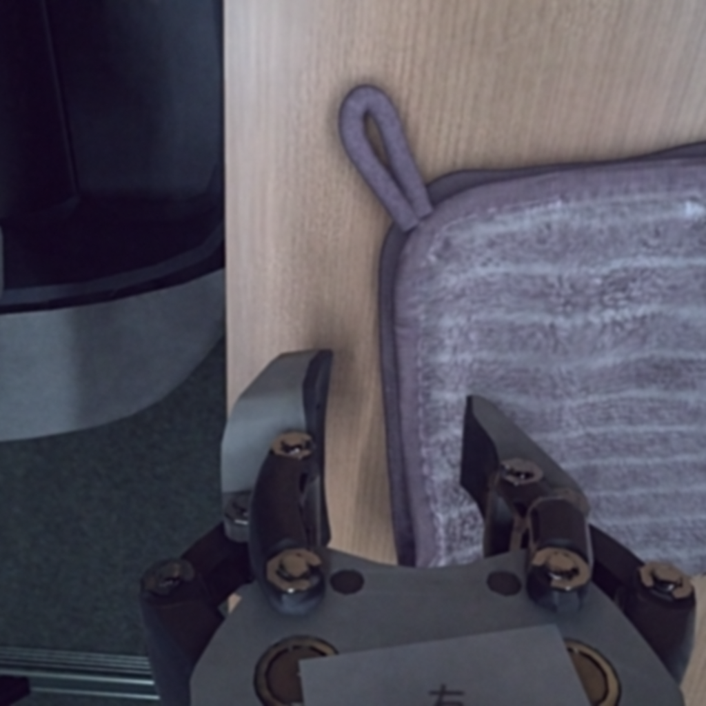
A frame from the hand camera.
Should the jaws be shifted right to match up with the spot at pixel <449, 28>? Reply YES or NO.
YES
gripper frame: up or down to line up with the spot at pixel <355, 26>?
up
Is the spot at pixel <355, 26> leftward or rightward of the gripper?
left
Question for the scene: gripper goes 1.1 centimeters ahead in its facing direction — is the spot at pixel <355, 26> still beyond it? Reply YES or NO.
YES
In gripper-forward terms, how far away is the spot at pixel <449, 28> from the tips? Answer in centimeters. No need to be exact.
2 centimeters
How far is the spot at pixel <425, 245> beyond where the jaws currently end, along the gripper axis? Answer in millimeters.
9 millimeters
